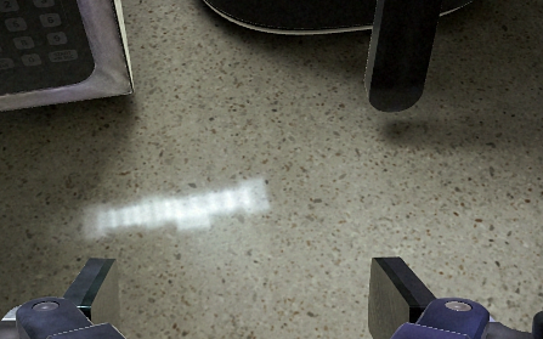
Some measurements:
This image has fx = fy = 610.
### Any idea how far the spot at column 74, row 170 is from the spot at column 531, row 83? [centimeters] A rough figure will do.
Approximately 34 centimeters.

### Tell me the distance from the camera to the spot at column 52, row 46. [centimeters] A rough figure will do.
The spot at column 52, row 46 sits about 35 centimeters away.

### How far apart are the spot at column 107, row 181 and the spot at column 52, row 46 in real space, point to point? [centimeters] A rough figure will do.
Close to 10 centimeters.

### which one is more distant the spot at column 107, row 181 or the spot at column 531, row 83
Looks like the spot at column 531, row 83.

### Find the distance between the spot at column 51, row 73 and the camera. [centimeters] A rough figure will do.
Somewhere near 37 centimeters.

